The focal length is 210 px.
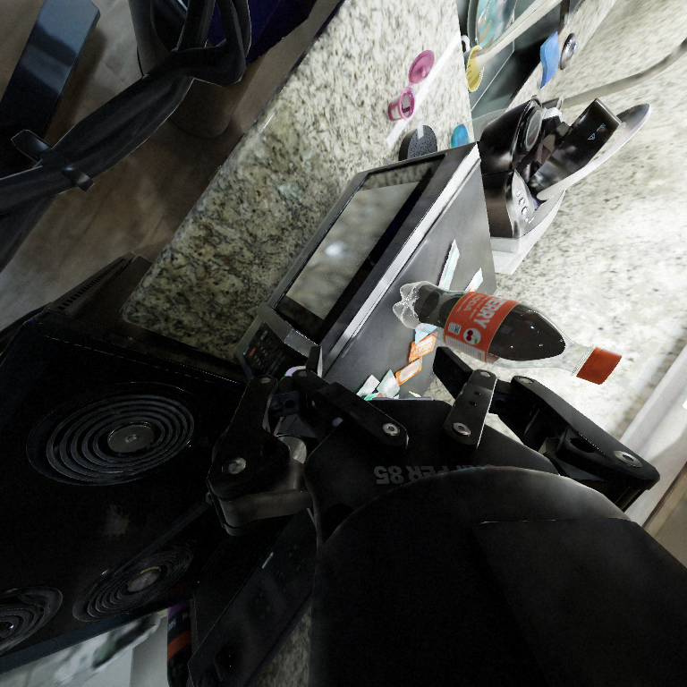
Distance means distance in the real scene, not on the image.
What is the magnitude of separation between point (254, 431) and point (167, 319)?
1.474 ft

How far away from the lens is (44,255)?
0.80 m

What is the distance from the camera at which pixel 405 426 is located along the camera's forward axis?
84mm

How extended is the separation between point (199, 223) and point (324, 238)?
0.729 ft

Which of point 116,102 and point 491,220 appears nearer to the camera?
point 116,102

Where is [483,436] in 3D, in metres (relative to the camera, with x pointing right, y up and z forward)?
(0.053, -0.035, 0.080)

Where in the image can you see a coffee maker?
(519, 194)

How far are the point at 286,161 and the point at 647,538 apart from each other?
1.824 feet

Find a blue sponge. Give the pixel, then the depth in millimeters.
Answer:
[550, 51], 680 millimeters

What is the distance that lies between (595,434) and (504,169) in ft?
1.79

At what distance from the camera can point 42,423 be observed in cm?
31.8

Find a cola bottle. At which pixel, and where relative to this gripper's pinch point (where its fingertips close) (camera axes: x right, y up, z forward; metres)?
(431, 305), offset (0.085, 0.053, 0.093)

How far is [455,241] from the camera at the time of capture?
1.126 ft

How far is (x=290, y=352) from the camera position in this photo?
0.34 meters

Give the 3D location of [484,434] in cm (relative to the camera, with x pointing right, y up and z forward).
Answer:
(5.4, -3.5, 8.1)

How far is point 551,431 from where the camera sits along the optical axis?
9.3 centimetres

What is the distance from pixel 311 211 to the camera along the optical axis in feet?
1.55

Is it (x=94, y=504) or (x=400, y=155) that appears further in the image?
(x=400, y=155)

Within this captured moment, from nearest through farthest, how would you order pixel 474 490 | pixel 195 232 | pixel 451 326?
pixel 474 490, pixel 451 326, pixel 195 232

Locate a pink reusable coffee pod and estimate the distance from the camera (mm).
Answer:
(416, 72), 418 mm

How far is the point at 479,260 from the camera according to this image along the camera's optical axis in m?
0.41
